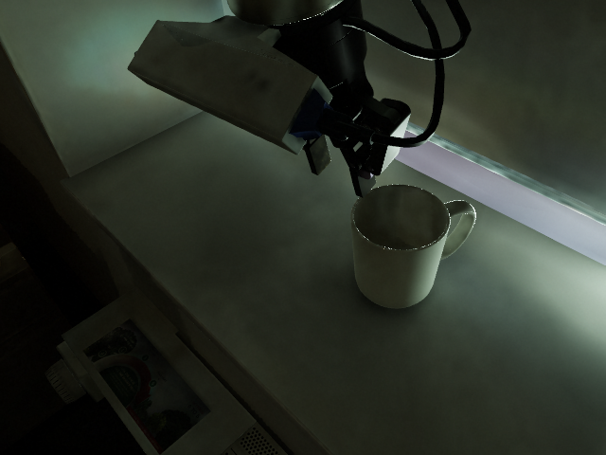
greater camera distance (the white cup at [417, 243], the point at [216, 187]):
The point at [216, 187]
greater camera distance (the point at [35, 251], the point at [521, 314]):
The point at [35, 251]
greater camera distance (the point at [572, 433], the point at [26, 253]):
The point at [26, 253]
